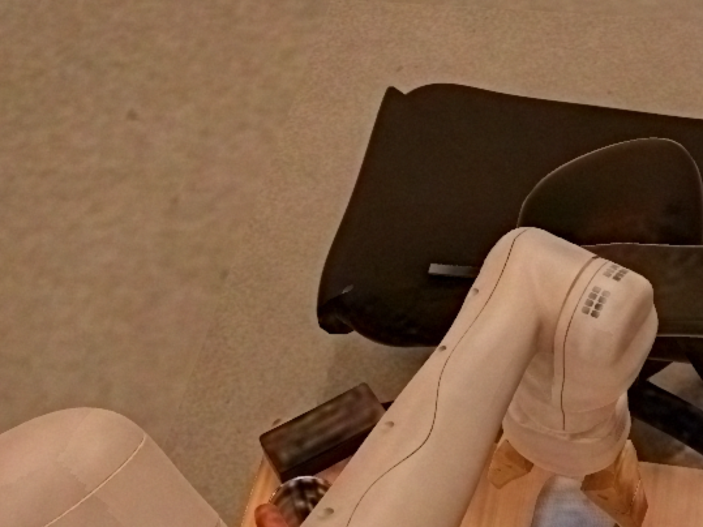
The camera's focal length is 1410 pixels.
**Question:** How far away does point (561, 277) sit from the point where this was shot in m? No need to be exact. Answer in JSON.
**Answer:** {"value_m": 1.0}

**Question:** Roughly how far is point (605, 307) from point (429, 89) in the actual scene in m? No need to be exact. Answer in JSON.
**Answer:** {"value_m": 0.8}

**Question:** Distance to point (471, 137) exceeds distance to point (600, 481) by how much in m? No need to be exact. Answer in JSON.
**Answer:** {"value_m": 0.5}

